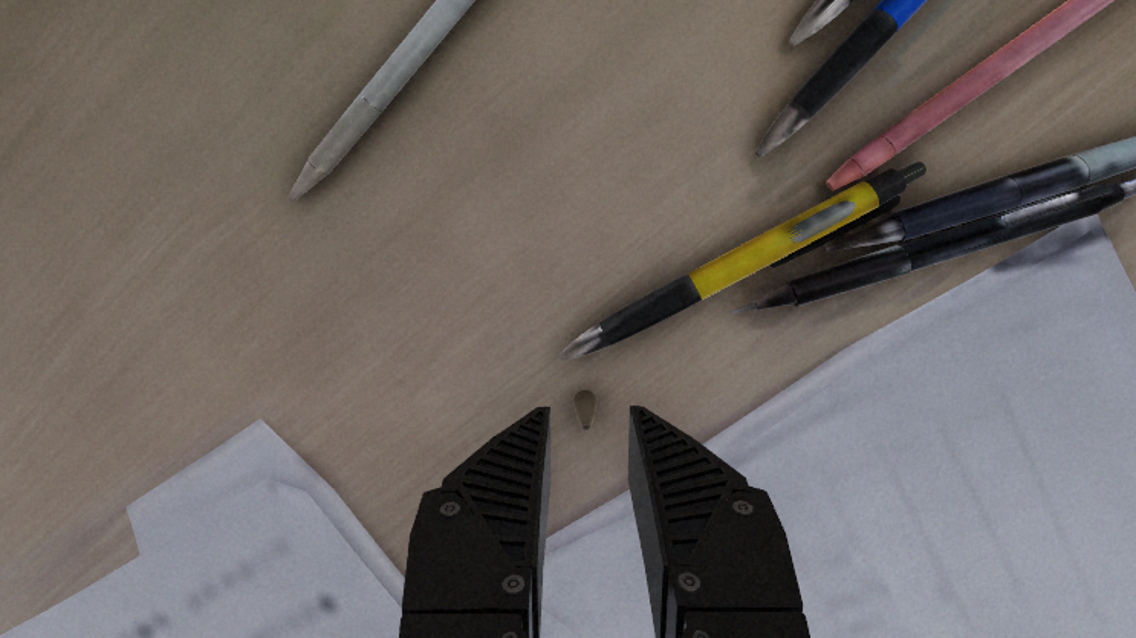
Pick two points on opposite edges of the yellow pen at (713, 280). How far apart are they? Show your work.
Actual size ≈ 14.6 cm
Opposite edges: (561, 360), (926, 169)
Apparent size = √((926 - 561)² + (360 - 169)²) = 412 px
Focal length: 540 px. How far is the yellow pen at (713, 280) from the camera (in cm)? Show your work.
Distance = focal length × actual size / apparent size = 540 × 14.6 / 412 = 19.1 cm
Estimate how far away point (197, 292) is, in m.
0.208
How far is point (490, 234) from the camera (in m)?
0.202
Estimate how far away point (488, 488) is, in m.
0.135
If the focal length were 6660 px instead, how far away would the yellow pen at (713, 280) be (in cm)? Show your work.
Distance = focal length × actual size / apparent size = 6660 × 14.6 / 412 = 236.0 cm
